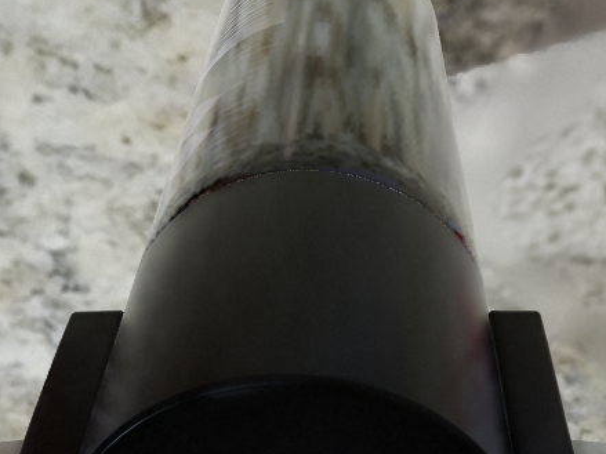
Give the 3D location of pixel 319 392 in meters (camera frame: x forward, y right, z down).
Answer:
(0.118, 0.002, 0.016)

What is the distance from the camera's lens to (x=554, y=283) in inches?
13.13

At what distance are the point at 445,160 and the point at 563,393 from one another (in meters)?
0.185

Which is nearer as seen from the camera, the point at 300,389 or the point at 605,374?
the point at 300,389

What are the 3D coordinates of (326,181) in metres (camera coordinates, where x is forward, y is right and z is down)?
(0.156, 0.003, -0.006)

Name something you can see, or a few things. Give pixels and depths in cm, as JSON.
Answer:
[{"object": "spray can", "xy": [322, 32], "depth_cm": 20.7}]

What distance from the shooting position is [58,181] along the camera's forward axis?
1.070 ft

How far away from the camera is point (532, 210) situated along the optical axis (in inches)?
12.74

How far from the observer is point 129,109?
316mm

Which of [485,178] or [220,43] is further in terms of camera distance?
[485,178]

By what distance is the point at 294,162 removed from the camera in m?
0.161

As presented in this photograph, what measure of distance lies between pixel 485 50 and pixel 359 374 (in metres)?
0.199

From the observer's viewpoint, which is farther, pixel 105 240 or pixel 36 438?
pixel 105 240

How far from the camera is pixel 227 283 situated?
136 mm

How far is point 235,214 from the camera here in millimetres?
151

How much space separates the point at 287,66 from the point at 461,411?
8.6 centimetres

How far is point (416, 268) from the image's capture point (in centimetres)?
14.4

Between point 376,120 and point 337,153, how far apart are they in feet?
0.053
